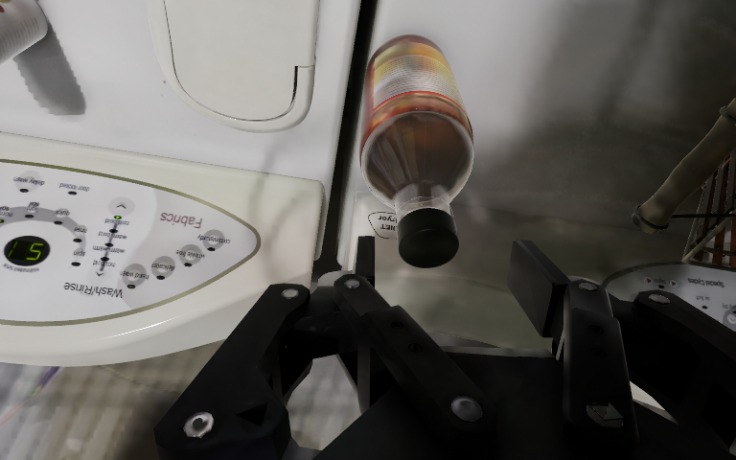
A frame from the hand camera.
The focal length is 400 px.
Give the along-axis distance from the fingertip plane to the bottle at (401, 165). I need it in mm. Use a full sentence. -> The forward distance from the fingertips along the gripper's pointing direction to the bottle at (401, 165) is 52 mm.
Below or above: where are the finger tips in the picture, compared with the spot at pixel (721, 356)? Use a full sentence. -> In the picture, the finger tips are above the spot at pixel (721, 356).
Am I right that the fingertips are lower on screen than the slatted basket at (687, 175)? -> Yes.
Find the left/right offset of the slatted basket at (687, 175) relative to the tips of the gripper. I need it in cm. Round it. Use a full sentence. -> The left-right offset of the slatted basket at (687, 175) with respect to the end effector is 17 cm to the right.
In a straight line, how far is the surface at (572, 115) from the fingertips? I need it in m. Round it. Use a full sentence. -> The Euclidean distance from the gripper fingertips to the surface at (572, 115) is 0.25 m.
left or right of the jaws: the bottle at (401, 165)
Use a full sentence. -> Relative to the end effector, the bottle at (401, 165) falls on the left.
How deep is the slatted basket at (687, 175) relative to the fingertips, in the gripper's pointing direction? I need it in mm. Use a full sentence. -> The approach-axis offset between the TCP and the slatted basket at (687, 175) is 93 mm.
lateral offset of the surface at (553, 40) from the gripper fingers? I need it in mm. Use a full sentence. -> The off-center distance of the surface at (553, 40) from the gripper centerline is 109 mm to the right.
